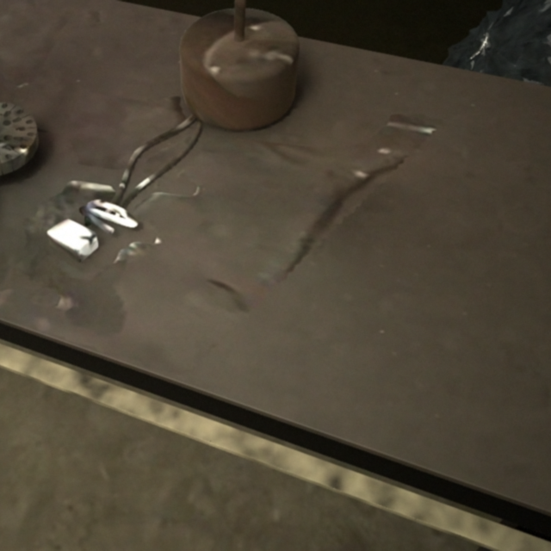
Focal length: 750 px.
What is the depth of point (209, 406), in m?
0.59
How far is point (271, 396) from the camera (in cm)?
56.2
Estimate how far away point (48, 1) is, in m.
0.91
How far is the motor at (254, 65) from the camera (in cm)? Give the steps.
Real span ≈ 11.2 cm
Endpoints: (179, 65), (297, 65)
Span in pixels = 297 − 179 = 118 px
Distance from the camera = focal length × real span ÷ span in pixels = 750 × 11.2 ÷ 118 = 71.2 cm
